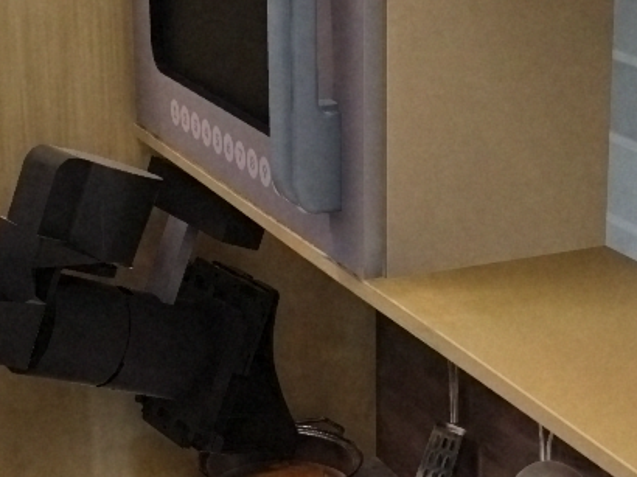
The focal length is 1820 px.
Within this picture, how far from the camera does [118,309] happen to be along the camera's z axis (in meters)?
0.98

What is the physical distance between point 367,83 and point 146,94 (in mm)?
298

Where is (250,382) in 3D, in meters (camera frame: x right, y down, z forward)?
(-0.039, 0.084, 1.059)

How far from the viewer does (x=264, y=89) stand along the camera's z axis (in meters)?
0.88

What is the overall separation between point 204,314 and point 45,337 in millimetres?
104

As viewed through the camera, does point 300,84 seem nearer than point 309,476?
Yes

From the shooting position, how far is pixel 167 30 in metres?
1.00

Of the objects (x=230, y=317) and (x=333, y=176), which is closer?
(x=333, y=176)

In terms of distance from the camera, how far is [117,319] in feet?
3.19

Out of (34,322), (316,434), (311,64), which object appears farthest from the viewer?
(316,434)

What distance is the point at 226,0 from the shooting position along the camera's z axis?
910 mm

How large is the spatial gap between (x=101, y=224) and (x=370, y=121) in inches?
9.41

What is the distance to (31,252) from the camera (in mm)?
940

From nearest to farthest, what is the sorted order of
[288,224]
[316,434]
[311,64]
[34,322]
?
[311,64] < [288,224] < [34,322] < [316,434]

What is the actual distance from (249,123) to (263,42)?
1.60 inches

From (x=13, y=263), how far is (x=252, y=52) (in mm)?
177

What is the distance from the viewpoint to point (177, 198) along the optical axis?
1011 millimetres

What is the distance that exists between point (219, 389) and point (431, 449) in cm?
13.3

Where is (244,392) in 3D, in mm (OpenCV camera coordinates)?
(-43, 89, 1059)

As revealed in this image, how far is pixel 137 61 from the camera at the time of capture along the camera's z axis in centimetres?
103.5

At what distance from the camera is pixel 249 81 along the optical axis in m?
0.90

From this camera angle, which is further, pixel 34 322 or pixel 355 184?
pixel 34 322

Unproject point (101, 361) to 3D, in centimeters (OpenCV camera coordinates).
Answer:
(-11.5, 6.5, 97.1)
